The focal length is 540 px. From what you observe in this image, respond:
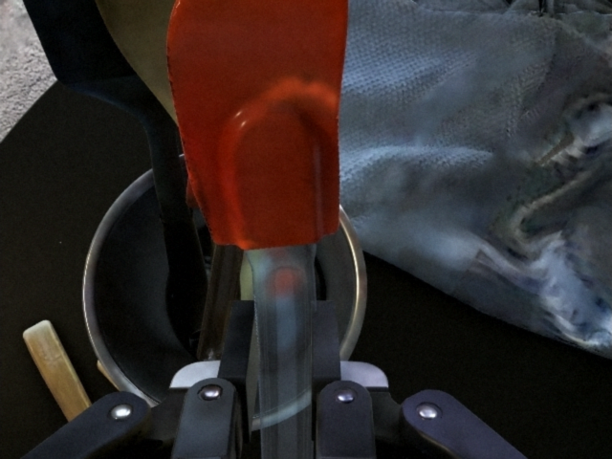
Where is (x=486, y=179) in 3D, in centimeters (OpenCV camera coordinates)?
(14.6, -4.1, 43.7)

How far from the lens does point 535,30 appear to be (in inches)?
17.49

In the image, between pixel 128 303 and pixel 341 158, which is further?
pixel 341 158

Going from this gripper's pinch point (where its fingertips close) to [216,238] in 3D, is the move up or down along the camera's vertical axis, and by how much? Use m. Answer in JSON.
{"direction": "up", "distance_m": 0.028}

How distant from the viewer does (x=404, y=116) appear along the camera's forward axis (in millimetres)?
441

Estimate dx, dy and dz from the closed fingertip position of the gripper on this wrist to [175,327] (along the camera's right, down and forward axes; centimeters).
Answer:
(-9.5, 4.6, 25.3)

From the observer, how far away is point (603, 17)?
0.438m

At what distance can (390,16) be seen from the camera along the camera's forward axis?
17.85 inches

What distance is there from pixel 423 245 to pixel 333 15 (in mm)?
329

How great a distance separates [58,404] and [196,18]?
0.393m

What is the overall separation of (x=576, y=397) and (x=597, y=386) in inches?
0.76

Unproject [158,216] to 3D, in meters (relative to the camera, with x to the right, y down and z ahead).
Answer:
(-0.091, -0.008, 0.332)

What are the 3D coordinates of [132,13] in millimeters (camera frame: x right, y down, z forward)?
(-65, -81, 203)

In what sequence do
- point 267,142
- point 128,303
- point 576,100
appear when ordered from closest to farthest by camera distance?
point 267,142
point 128,303
point 576,100

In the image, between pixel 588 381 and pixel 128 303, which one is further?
pixel 588 381

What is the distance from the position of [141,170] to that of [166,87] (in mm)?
223

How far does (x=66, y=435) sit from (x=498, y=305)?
366 mm

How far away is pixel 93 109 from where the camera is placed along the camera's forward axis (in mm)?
450

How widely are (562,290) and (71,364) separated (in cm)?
38.4

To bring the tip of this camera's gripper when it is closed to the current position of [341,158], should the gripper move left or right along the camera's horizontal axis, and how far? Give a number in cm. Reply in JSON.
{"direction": "right", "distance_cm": 3.5}

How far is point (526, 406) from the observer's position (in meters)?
0.423

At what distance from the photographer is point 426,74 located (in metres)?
0.445

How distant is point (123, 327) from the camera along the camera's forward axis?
0.307 m

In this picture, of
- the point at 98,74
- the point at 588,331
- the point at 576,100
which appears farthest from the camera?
the point at 576,100

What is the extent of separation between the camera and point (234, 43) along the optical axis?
106mm

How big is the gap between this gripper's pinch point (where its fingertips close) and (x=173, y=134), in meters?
0.140
